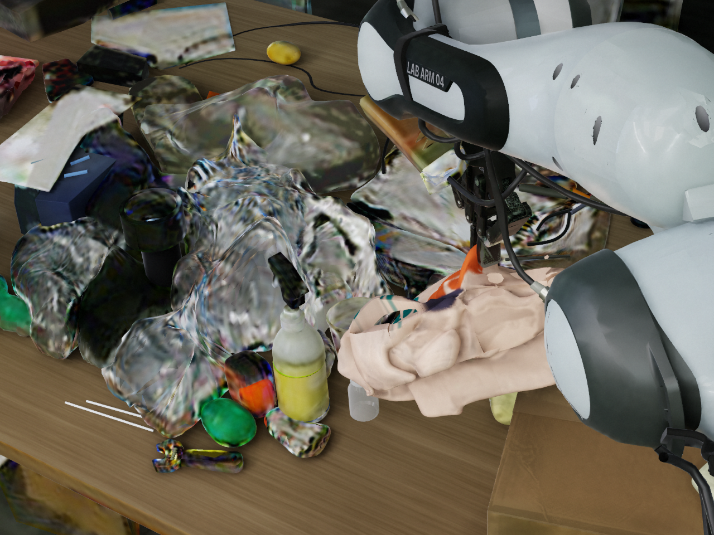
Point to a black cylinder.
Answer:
(174, 230)

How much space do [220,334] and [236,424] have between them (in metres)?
0.195

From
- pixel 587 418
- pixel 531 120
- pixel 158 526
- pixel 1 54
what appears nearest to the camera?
pixel 587 418

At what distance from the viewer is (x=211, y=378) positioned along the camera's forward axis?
5.813ft

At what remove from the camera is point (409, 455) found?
5.536 ft

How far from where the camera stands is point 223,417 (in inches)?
67.36

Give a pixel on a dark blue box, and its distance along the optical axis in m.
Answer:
(80, 184), 2.014 m

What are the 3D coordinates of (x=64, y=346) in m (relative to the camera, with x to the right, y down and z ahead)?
(-0.404, 0.109, 1.833)

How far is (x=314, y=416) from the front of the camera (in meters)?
1.730

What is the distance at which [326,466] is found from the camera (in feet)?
5.515

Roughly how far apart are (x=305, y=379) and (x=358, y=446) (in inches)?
4.41

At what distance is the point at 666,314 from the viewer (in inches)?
26.86

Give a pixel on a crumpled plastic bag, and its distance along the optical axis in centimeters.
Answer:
(346, 250), 188.2 centimeters

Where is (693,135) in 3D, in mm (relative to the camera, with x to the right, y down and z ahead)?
(180, -71, 712)

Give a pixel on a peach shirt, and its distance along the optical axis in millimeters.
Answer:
(434, 351), 1261 millimeters

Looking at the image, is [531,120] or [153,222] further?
[153,222]

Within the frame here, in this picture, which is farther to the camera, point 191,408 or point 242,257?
point 242,257

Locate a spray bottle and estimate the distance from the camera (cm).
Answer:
(289, 354), 166.5 cm

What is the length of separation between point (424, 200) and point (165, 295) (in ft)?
1.390

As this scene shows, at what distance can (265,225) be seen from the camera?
1.825 meters

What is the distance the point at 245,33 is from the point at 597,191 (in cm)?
189.0

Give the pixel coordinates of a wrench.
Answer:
(206, 457)

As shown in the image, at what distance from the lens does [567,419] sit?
1.363 meters
